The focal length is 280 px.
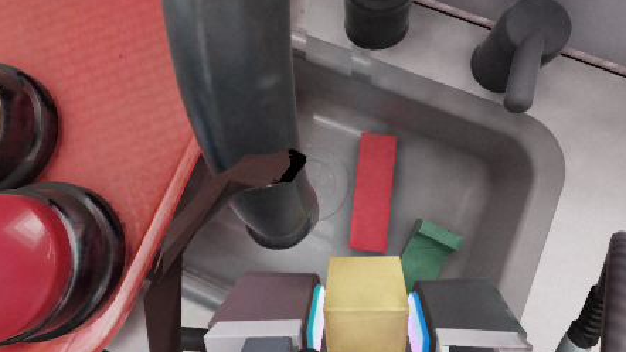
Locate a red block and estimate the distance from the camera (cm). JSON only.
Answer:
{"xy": [371, 181], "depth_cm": 21.6}

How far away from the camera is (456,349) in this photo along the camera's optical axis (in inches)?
2.71

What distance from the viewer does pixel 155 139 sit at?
0.195 metres

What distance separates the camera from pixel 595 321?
6.3 cm

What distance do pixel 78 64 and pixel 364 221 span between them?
0.218m

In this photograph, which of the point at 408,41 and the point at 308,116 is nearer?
the point at 408,41

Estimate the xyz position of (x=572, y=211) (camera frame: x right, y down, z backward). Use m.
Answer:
(0.156, 0.021, -0.145)

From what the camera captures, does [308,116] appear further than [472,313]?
Yes

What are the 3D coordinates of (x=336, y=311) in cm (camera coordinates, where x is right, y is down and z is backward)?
(1.0, 4.6, -9.7)

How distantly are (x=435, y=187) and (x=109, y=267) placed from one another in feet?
0.716

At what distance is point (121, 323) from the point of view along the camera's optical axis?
0.561ft

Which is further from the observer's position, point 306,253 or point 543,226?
point 306,253

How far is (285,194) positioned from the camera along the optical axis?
6.5cm

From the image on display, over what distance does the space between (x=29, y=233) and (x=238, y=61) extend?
0.173 metres

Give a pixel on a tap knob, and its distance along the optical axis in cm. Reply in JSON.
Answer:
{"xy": [536, 17], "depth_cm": 12.1}

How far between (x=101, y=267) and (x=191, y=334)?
0.117 m

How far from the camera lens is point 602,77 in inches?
5.87

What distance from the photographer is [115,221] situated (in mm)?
187

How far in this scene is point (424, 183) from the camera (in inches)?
8.73
